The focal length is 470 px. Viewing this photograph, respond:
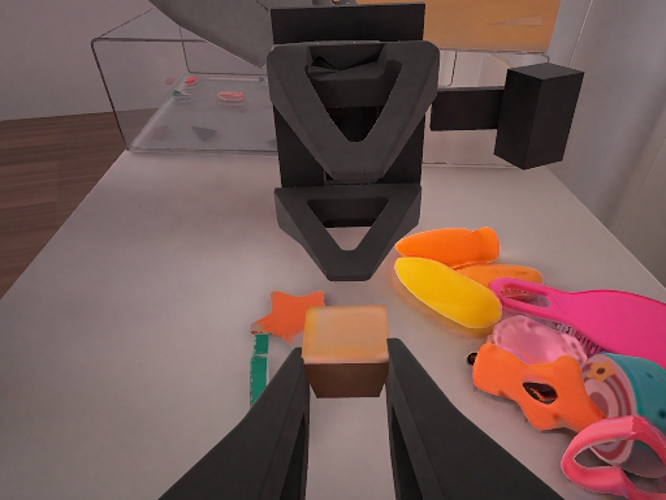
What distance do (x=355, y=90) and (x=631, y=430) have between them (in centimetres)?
19.9

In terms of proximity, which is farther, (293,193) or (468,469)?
(293,193)

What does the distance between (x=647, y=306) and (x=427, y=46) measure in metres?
0.24

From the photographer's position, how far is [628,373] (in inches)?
9.16

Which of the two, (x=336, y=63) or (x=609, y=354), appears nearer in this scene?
(x=336, y=63)

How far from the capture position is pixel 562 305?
30.5 centimetres

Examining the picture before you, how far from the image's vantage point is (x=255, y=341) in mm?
253

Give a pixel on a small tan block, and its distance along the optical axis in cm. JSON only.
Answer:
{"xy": [354, 332], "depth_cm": 10.9}

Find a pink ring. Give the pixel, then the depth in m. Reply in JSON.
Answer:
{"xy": [606, 478], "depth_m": 0.219}

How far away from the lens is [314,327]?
0.11 metres

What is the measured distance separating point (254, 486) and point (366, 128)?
0.620 feet

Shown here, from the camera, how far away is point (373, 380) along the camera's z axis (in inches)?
4.14

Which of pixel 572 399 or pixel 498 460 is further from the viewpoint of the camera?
pixel 572 399

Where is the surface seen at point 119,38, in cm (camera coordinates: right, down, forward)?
(-19.5, -19.3, 42.8)

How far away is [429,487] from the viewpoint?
6.2 centimetres

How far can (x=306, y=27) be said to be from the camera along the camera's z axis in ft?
0.66

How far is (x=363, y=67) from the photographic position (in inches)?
7.26

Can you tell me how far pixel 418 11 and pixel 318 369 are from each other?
6.39 inches

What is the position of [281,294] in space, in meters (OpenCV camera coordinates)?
(-0.036, 0.031, 0.325)
